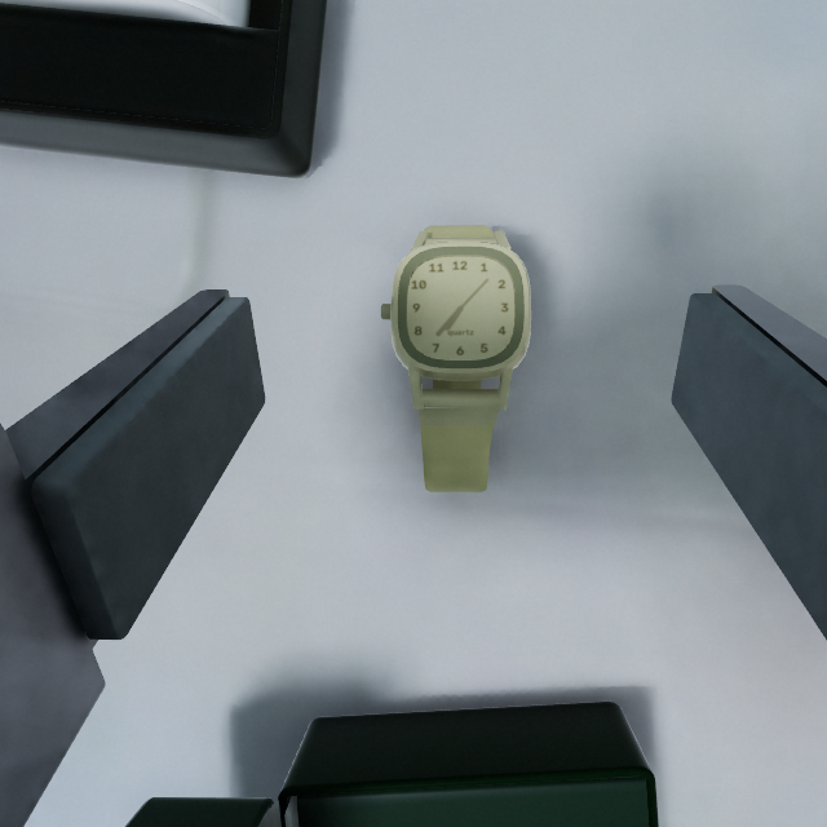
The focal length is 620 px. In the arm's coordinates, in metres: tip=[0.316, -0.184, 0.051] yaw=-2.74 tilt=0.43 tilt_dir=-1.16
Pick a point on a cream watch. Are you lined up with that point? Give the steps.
Cream watch: at (443, 297)
Going straight down, the gripper lands at: (463, 358)
Error right in the image ≈ -0.005 m
Error up in the image ≈ 0.014 m
Image right, in the arm's axes = (cos(yaw), sin(yaw)) = (cos(-2.74), sin(-2.74)) = (-0.920, -0.391)
Image up, in the arm's axes = (-sin(yaw), cos(yaw)) = (0.391, -0.920)
Move = error right × image right + error up × image up = -0.005 × (-0.920, -0.391) + 0.014 × (0.391, -0.920) = (0.010, -0.011) m
Target = tip + move = (0.316, -0.184) + (0.010, -0.011) = (0.326, -0.195) m
Length of the move = √(0.010² + (-0.011)²) = 0.015 m
Lined up (within 0.02 m)? 0.015 < 0.02, so yes
